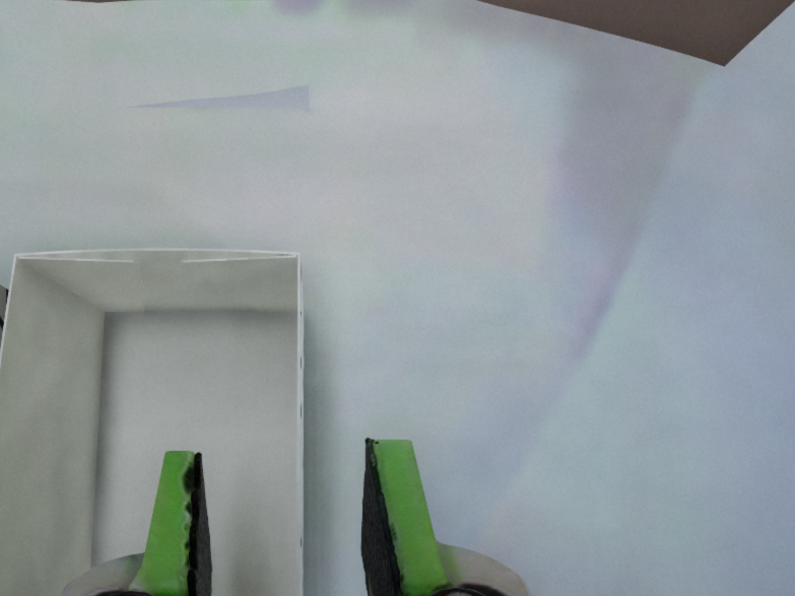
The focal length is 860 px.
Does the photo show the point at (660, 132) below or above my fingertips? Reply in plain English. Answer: In the photo, the point at (660, 132) is above the fingertips.
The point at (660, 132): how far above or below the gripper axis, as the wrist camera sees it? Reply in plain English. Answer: The up/down move of the end effector in its own frame that lines it up with the point at (660, 132) is 5.4 cm up.
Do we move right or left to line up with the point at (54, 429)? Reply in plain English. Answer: From the hand's current position, the point at (54, 429) is to the left.
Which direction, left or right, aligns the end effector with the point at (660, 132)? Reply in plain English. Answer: The side of the gripper that the point at (660, 132) is on is the right.
